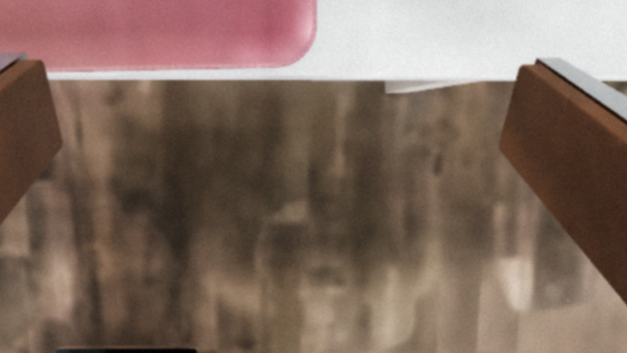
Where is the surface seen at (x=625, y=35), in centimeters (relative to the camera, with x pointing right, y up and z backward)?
(18.0, 8.1, -30.6)

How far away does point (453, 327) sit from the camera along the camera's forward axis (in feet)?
3.692

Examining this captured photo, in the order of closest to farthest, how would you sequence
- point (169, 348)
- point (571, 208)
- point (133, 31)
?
point (571, 208)
point (133, 31)
point (169, 348)

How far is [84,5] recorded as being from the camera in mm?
278

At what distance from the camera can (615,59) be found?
0.307 meters

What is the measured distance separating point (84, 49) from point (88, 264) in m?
0.881

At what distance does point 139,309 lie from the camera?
1.066 meters

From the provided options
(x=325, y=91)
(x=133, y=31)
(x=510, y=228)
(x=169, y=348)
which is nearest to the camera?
(x=133, y=31)

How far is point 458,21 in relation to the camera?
0.297m

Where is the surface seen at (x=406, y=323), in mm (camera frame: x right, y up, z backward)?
(205, -324, -1116)

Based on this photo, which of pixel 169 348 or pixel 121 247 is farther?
pixel 121 247

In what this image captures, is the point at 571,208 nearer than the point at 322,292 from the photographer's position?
Yes

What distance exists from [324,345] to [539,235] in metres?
0.526

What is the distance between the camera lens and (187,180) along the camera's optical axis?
3.409 feet

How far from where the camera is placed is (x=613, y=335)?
115.6cm

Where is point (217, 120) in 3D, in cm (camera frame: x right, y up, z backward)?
(-19.8, 11.5, -102.8)

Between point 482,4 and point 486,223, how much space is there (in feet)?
2.859

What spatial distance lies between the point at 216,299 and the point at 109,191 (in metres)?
0.323

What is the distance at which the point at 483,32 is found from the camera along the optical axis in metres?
0.299

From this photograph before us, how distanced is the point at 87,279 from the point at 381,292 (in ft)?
2.093

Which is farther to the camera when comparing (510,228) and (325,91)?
(510,228)

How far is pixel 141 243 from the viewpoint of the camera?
41.27 inches

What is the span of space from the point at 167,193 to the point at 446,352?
708mm
